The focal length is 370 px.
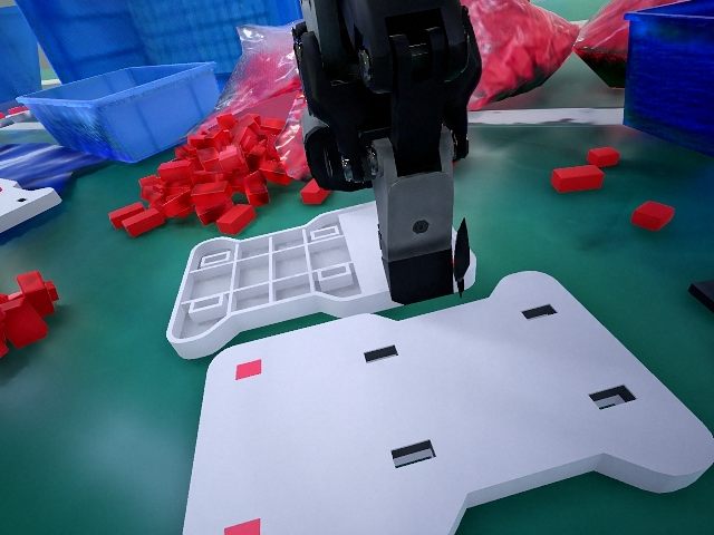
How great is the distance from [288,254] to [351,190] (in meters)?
0.055

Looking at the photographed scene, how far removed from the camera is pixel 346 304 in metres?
0.139

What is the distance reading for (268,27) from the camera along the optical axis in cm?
31.4

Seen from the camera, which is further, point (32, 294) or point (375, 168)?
point (32, 294)

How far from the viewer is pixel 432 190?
9.9 centimetres

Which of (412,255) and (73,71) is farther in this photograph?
(73,71)

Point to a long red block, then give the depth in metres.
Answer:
[137, 227], 0.226 metres

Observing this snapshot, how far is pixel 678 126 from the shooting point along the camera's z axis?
0.208 metres

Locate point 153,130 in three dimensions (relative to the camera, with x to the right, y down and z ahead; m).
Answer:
(-0.195, -0.131, 0.350)

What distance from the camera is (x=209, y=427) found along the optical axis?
0.105 metres

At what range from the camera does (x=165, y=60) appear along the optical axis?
68.4 centimetres

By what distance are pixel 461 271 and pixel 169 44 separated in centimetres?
77.1

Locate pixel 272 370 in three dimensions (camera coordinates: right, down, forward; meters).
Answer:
(-0.027, 0.033, 0.117)

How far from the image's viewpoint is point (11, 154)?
1.405 ft

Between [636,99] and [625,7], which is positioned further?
[625,7]

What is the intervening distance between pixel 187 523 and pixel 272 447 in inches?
0.95

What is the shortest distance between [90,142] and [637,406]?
465mm

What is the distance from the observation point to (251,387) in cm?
11.3
